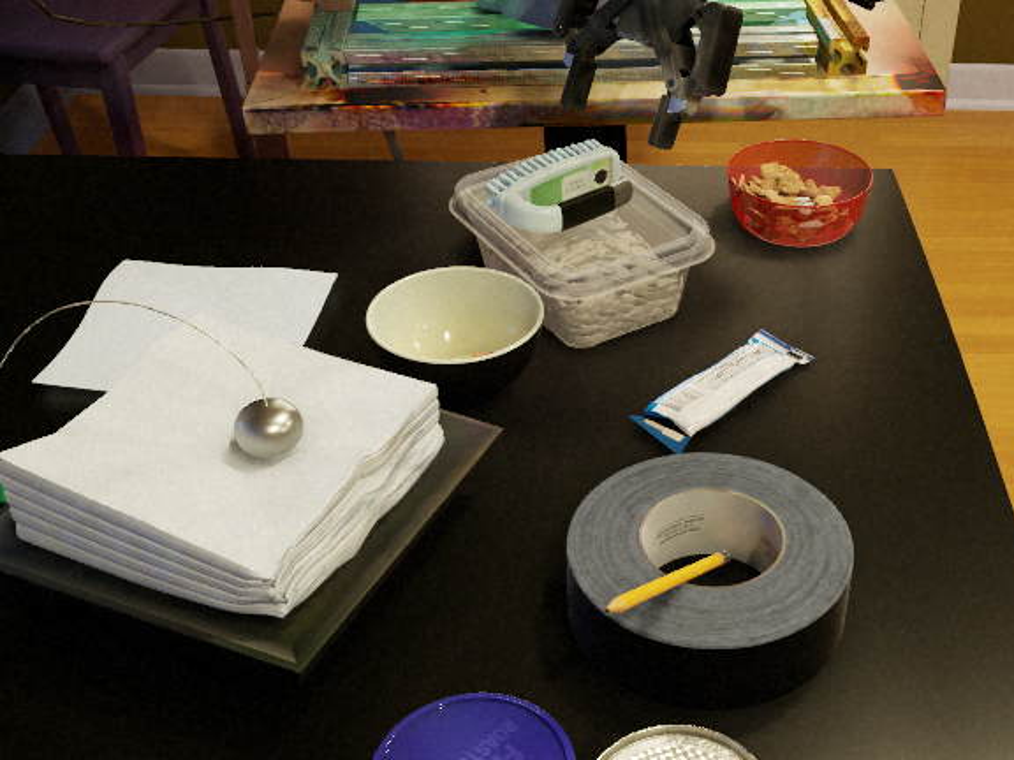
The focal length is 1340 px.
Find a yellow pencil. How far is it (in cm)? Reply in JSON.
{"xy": [682, 577], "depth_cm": 69.1}
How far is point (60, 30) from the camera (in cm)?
213.1
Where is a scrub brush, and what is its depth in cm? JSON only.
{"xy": [551, 197], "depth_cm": 96.3}
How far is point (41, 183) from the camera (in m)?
1.132
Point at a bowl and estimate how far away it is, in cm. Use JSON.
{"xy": [416, 333], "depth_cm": 91.1}
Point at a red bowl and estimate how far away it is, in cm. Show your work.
Pixel: (837, 173)
Edge pixels: (731, 192), (867, 192)
Size in pixels = 867 − 731 = 136 px
Real size ≈ 10.9 cm
Distance from the camera = focal length × real size / size in pixels = 1340 × 10.9 / 136 = 107.4 cm
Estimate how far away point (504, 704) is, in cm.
60.8
